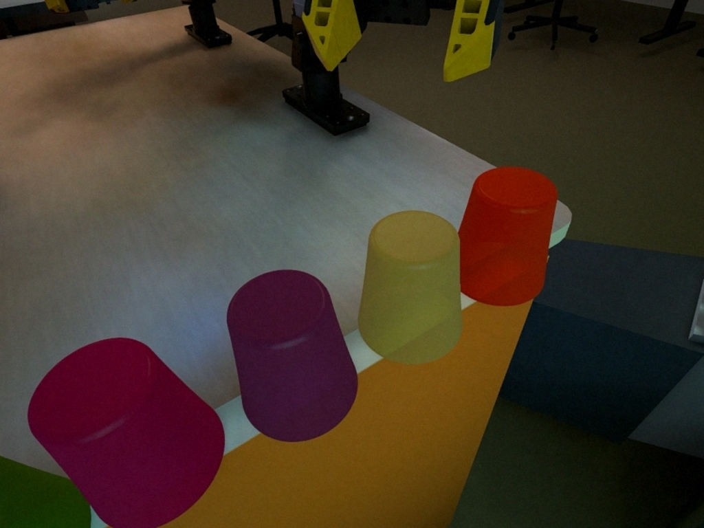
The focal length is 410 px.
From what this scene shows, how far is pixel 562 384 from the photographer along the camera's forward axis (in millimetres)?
964

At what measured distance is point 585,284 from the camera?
0.872 metres

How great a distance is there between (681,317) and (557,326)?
0.718 ft

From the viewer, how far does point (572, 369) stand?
3.014 feet

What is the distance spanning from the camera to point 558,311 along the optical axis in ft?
2.737

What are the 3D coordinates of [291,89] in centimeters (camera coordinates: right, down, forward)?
(-11.3, -32.8, 78.0)

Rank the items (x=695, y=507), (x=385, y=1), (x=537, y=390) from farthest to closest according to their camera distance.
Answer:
(x=537, y=390), (x=695, y=507), (x=385, y=1)

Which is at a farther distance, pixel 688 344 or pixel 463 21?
pixel 688 344

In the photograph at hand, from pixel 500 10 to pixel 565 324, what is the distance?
731 mm

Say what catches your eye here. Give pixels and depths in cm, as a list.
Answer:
- purple plastic cup (294, 405): 23.1 cm
- orange plastic cup (504, 248): 28.9 cm
- magenta plastic cup (131, 458): 19.0 cm
- yellow plastic cup (411, 324): 26.4 cm

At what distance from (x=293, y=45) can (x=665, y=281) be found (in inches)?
34.10

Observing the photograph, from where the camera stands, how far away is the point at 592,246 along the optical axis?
3.138 feet

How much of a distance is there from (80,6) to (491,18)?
872mm

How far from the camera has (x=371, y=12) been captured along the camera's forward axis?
338 mm

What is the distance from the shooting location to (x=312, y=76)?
66.8 cm

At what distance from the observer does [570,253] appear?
944mm

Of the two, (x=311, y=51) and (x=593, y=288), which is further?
(x=593, y=288)

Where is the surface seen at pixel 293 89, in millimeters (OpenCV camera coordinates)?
(-110, -326, 775)
